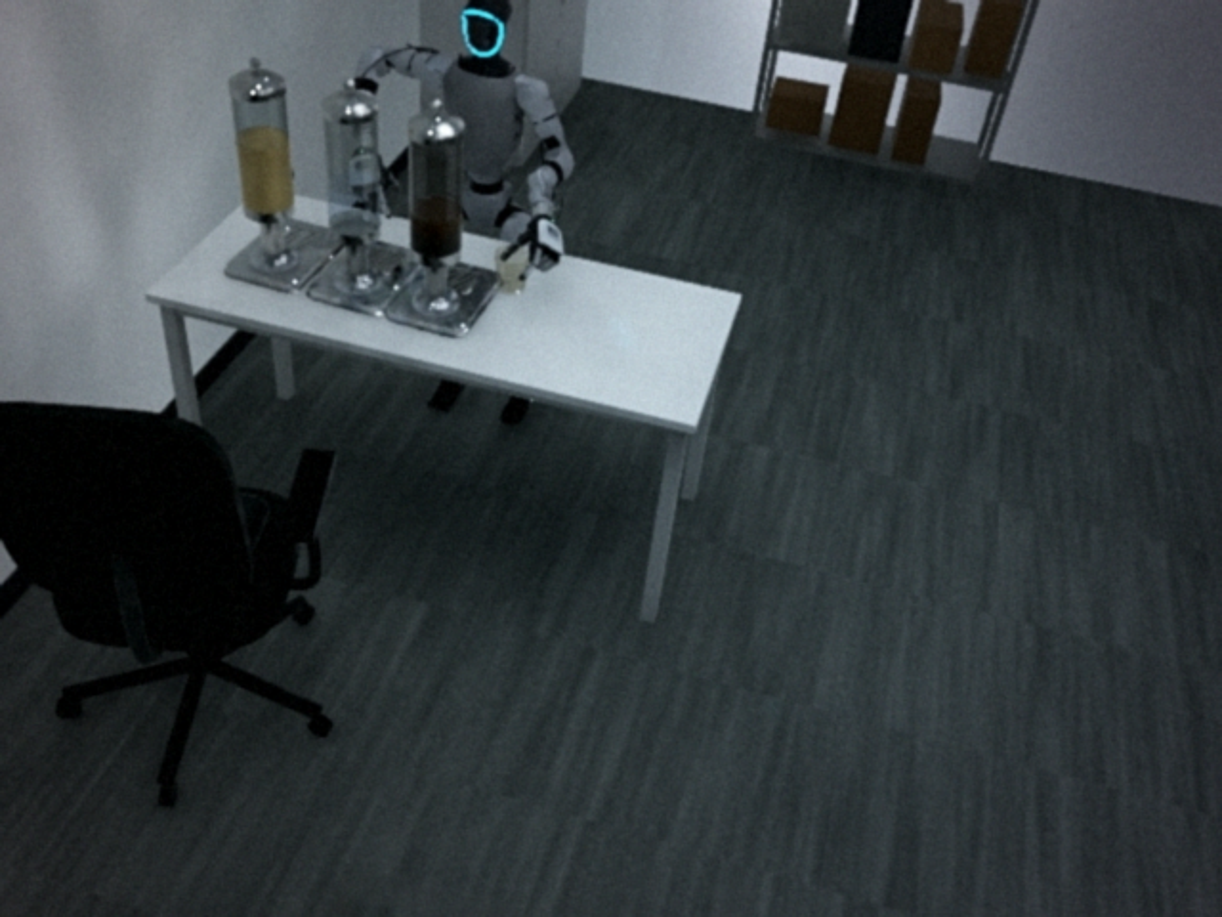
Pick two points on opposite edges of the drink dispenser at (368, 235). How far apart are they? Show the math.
Physical span ≈ 42.0 cm
Edge pixels: (361, 313), (378, 145)
Apparent span = √((378 − 361)² + (313 − 145)²) = 169 px
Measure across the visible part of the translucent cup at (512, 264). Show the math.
Physical span ≈ 13.2 cm
Edge pixels: (512, 244), (512, 296)
Apparent span = 296 − 244 = 52 px
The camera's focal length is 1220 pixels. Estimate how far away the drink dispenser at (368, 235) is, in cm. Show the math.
Distance from the camera = focal length × physical span ÷ apparent span = 1220 × 42.0 ÷ 169 = 303.2 cm
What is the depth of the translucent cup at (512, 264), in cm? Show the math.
Distance from the camera = focal length × physical span ÷ apparent span = 1220 × 13.2 ÷ 52 = 309.7 cm
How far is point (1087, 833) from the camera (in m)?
2.90
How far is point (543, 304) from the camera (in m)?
3.13
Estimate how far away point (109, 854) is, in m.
2.62
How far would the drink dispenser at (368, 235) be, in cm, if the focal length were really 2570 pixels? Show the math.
Distance from the camera = focal length × physical span ÷ apparent span = 2570 × 42.0 ÷ 169 = 638.7 cm
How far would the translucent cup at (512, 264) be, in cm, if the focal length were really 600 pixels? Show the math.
Distance from the camera = focal length × physical span ÷ apparent span = 600 × 13.2 ÷ 52 = 152.3 cm
